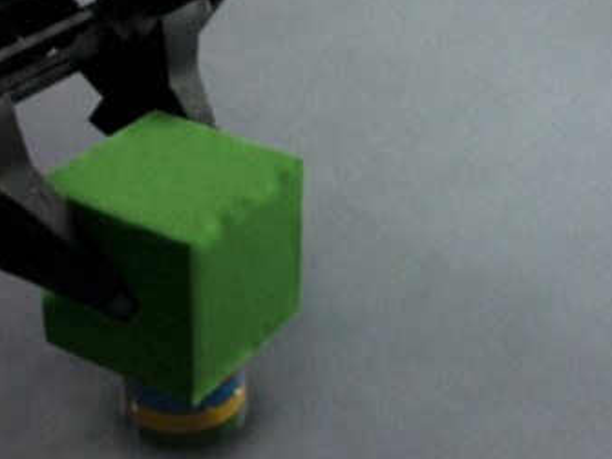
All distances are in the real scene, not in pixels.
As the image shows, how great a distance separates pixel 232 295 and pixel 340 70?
0.315 meters

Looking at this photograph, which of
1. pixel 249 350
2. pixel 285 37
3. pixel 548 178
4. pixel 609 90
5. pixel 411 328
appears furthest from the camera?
pixel 285 37

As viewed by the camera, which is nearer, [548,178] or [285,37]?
[548,178]

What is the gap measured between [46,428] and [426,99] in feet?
0.974

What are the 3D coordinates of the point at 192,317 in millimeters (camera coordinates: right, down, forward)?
(-33, 26, 376)

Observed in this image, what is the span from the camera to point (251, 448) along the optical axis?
43.6 cm

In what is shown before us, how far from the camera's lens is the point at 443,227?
555 mm

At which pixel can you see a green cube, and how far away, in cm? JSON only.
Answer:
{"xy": [221, 222], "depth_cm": 37.3}

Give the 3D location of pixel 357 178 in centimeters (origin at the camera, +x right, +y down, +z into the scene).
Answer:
(2.4, -2.4, 58.9)

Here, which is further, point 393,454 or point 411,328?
point 411,328

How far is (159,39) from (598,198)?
0.247m

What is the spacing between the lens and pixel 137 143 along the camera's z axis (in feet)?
1.346

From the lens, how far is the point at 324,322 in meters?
0.496

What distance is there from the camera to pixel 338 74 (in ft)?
2.239

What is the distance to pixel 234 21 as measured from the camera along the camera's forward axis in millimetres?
738

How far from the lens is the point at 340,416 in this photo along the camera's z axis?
1.478 feet

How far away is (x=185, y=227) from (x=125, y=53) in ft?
0.317

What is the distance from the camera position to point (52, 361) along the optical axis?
0.474 meters
